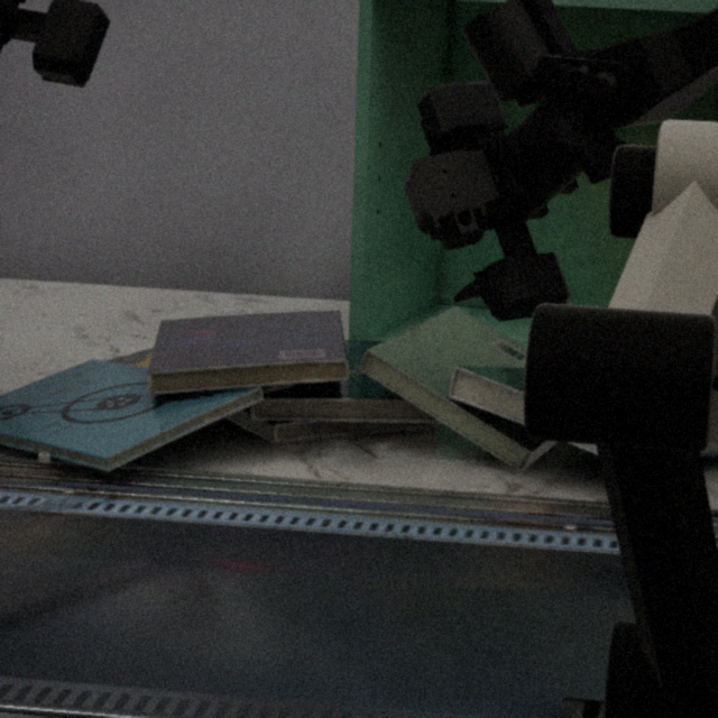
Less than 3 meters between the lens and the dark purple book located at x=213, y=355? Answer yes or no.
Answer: yes
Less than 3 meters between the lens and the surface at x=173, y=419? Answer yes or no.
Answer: yes
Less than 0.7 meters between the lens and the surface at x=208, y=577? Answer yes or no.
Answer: no
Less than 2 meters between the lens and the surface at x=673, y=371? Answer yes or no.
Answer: yes
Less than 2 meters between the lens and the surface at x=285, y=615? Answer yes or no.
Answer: yes
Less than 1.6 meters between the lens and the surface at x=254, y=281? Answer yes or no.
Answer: no
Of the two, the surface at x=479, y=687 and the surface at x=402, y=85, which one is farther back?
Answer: the surface at x=402, y=85
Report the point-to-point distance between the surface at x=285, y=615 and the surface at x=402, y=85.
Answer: 0.81 meters
